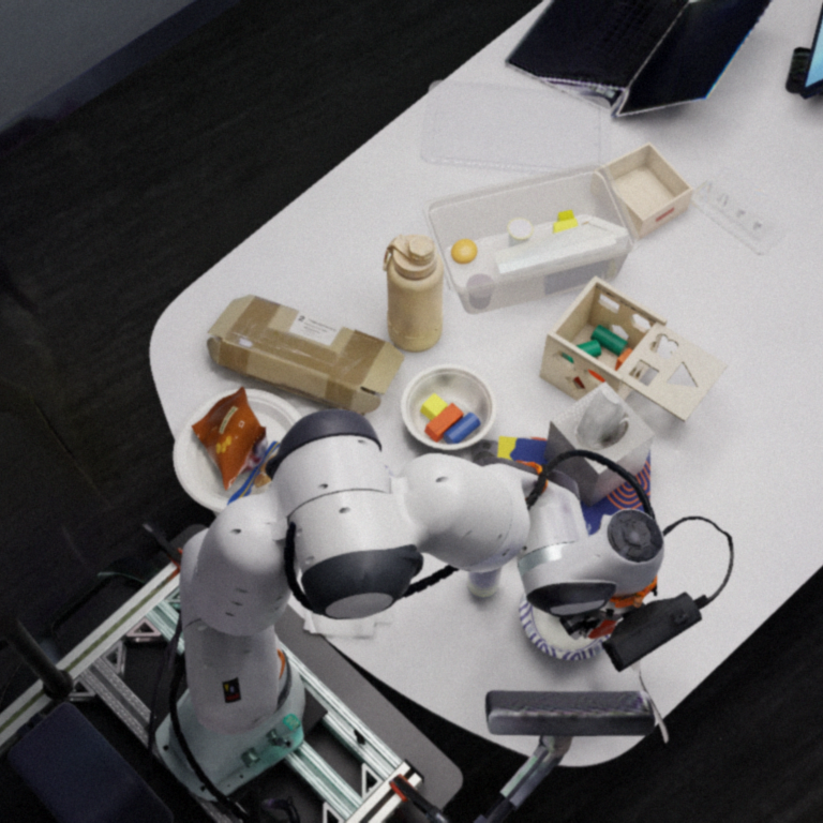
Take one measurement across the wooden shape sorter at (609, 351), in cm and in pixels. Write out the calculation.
Actual size ≈ 25.5 cm
Edges: (558, 319), (695, 407)
Size in the image = sqrt((695 - 558)^2 + (407 - 319)^2) = 163 px
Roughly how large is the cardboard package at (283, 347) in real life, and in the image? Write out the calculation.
Actual size ≈ 31.6 cm
Edges: (214, 323), (389, 384)
Size in the image = sqrt((389 - 214)^2 + (384 - 323)^2) = 185 px
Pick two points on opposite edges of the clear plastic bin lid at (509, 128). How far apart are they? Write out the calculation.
Actual size ≈ 35.1 cm
Edges: (423, 120), (610, 138)
Size in the image = sqrt((610 - 423)^2 + (138 - 120)^2) = 188 px
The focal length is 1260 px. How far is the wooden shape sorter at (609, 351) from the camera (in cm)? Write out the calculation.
Distance = focal length * actual size / size in the image = 1260 * 25.5 / 163 = 197.1 cm
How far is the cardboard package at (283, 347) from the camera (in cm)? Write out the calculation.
Distance = focal length * actual size / size in the image = 1260 * 31.6 / 185 = 215.2 cm
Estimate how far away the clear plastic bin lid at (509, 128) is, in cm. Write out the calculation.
Distance = focal length * actual size / size in the image = 1260 * 35.1 / 188 = 235.2 cm
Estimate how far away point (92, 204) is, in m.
3.255
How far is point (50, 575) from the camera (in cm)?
278.8
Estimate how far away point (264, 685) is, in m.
1.470
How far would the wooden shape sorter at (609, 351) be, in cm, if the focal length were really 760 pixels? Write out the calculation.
Distance = focal length * actual size / size in the image = 760 * 25.5 / 163 = 118.9 cm
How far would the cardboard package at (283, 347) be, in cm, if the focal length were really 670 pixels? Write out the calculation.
Distance = focal length * actual size / size in the image = 670 * 31.6 / 185 = 114.4 cm
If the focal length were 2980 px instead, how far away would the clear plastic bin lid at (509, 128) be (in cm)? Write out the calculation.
Distance = focal length * actual size / size in the image = 2980 * 35.1 / 188 = 556.4 cm
